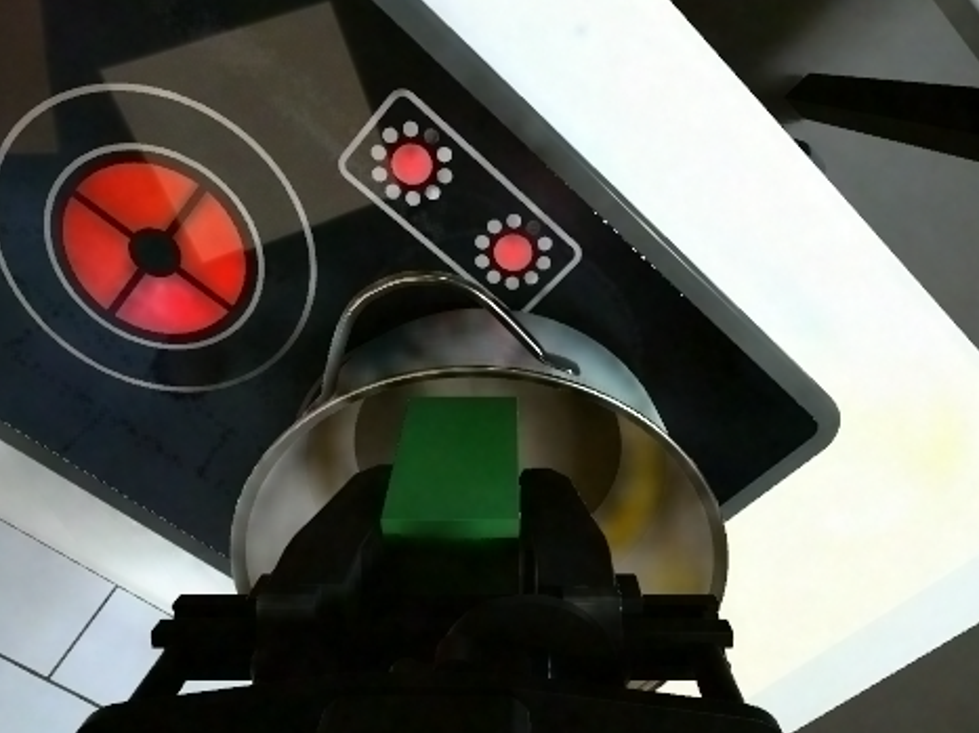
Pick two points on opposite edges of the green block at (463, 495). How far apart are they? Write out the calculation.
Real size ~ 2.6 cm
Edges: (386, 495), (518, 495)
Size in pixels = 518 - 386 = 132 px
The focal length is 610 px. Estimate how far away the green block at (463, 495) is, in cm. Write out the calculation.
Depth = focal length * real size / size in pixels = 610 * 2.6 / 132 = 12.0 cm
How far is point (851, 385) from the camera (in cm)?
19.2
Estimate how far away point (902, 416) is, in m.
0.196
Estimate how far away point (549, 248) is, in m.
0.171
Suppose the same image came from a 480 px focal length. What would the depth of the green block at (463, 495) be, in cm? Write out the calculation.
Depth = focal length * real size / size in pixels = 480 * 2.6 / 132 = 9.5 cm
